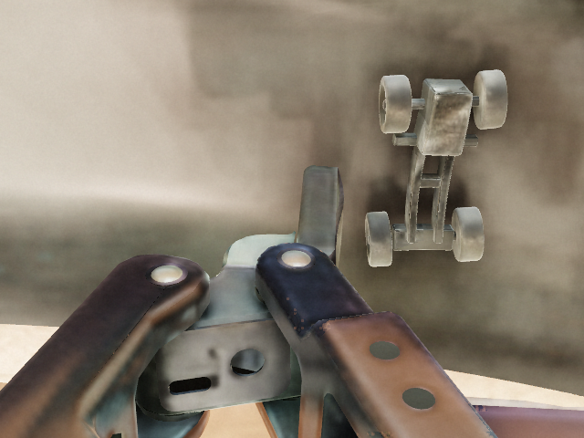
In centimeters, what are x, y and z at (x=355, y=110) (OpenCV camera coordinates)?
(1.3, -2.3, 17.3)

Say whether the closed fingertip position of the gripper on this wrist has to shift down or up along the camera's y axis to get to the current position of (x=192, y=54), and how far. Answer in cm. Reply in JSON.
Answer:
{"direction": "up", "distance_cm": 3.1}

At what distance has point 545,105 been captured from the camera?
6.80 inches

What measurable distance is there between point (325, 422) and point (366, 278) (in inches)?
3.48

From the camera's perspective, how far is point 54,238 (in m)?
0.176

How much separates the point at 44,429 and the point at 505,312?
127mm

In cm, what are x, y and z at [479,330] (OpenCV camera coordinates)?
(4.3, 2.6, 18.9)

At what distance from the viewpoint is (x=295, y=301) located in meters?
0.110

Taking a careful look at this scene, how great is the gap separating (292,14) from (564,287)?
8.8 centimetres

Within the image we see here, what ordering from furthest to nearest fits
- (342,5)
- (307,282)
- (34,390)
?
1. (342,5)
2. (307,282)
3. (34,390)

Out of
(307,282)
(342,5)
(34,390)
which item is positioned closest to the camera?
(34,390)

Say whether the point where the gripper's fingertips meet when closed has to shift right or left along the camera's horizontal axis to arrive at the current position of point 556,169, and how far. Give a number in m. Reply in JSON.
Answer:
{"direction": "right", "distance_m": 0.022}

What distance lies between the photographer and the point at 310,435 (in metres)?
0.105

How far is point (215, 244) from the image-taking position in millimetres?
182

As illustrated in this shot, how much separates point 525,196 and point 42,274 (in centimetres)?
10.6

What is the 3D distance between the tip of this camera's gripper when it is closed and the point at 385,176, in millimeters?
19

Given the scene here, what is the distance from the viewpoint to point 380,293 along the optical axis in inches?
7.37

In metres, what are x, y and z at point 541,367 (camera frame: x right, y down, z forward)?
(0.057, 0.034, 0.189)

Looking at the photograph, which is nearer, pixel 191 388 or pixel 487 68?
pixel 191 388

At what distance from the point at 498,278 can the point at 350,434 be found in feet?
0.315

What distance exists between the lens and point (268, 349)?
0.120 meters

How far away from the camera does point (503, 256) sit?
7.39 inches

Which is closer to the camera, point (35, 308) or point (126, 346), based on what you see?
point (126, 346)

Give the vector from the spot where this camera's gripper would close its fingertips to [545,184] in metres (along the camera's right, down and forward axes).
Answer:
(0.020, -0.006, 0.011)

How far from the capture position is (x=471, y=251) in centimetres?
17.2

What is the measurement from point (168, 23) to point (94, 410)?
9.2 centimetres
